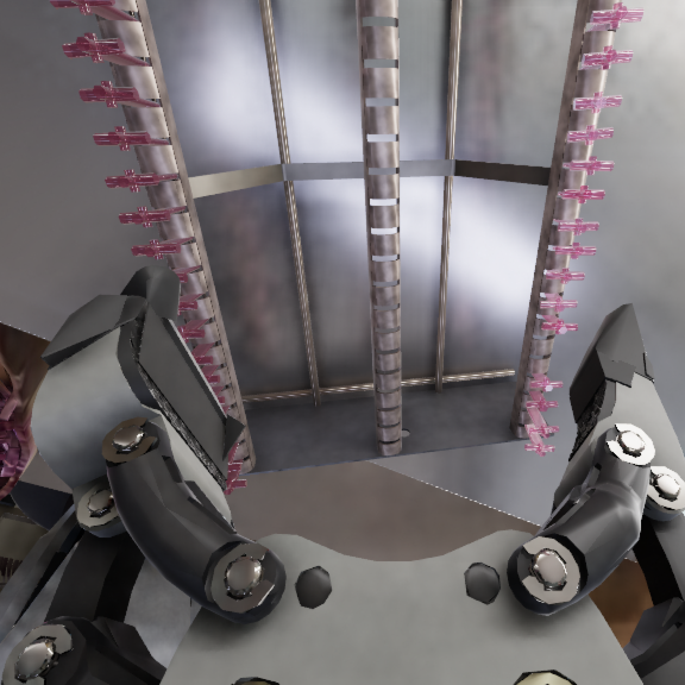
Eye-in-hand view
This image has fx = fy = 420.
**Question:** How far is the point at [117, 5] from the end of the gripper fingers, in cm? No need to be exact. Answer in JSON.
**Answer:** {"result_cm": 13}

**Question:** If we only count the gripper's forward direction, how far is the point at [425, 454] from the fingertips, in cm? No need to be exact. Answer in JSON.
**Answer:** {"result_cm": 6}

**Question:** With a tolerance of 5cm, is the gripper pointed at the point at [169, 188]? Answer in JSON.
**Answer:** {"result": false}

**Question:** How far is the point at [425, 454] laterally from where the fingertips are, in cm? No need to be exact. Answer in JSON. Use signs: + is right.
**Answer:** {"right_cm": 2}

**Question:** please estimate depth for the point at [169, 188]
(in cm) No need to be exact. Answer in JSON.
**Answer:** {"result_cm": 16}

